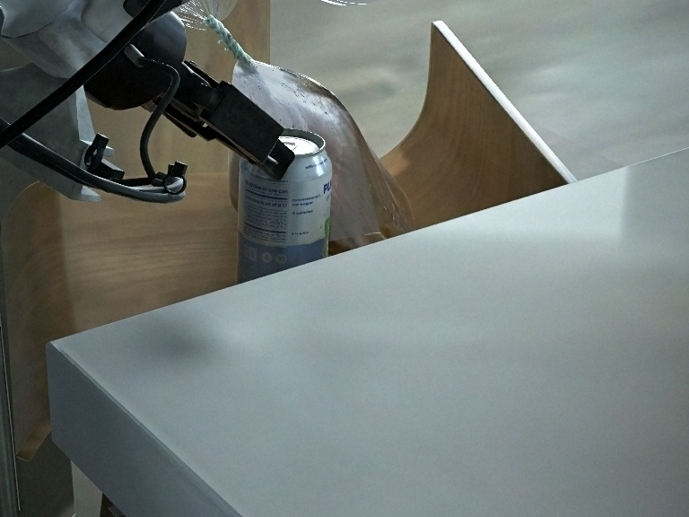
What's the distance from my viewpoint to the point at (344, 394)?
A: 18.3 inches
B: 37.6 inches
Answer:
A
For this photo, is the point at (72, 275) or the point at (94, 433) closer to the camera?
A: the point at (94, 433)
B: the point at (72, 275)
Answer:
A
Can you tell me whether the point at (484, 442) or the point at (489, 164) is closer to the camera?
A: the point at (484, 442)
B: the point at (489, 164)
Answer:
A
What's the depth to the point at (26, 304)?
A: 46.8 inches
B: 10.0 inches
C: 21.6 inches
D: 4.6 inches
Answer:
A
